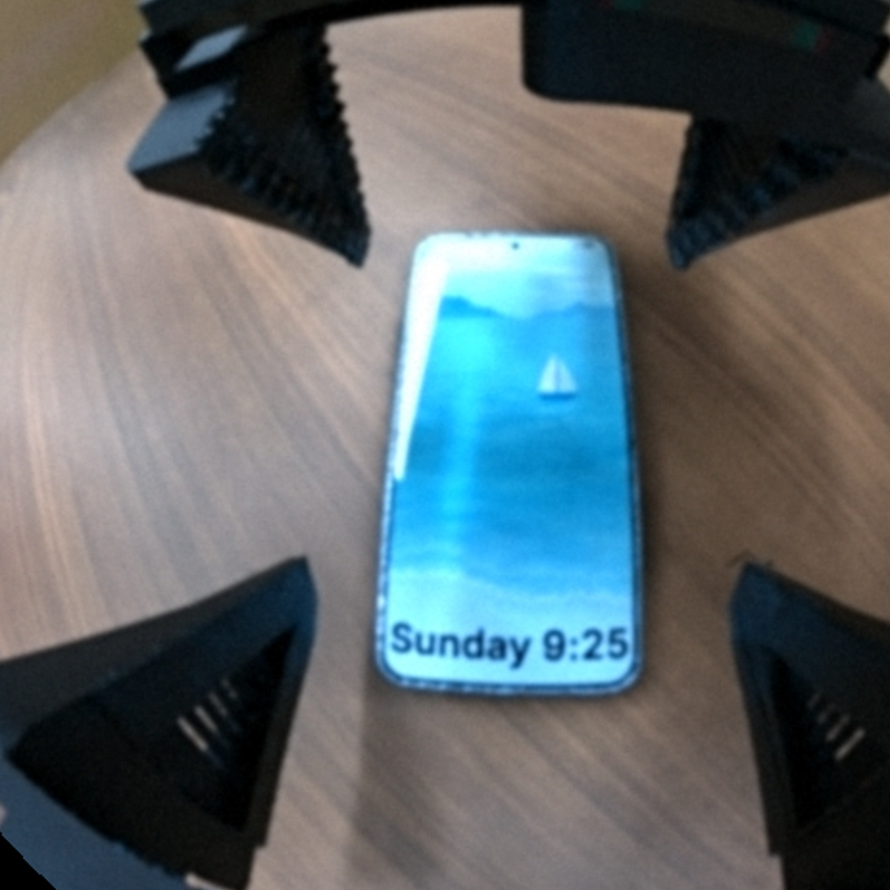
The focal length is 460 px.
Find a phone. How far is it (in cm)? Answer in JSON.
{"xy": [468, 468], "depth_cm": 12.7}
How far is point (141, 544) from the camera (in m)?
0.12
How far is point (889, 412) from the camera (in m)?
0.14
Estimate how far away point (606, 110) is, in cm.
20.6
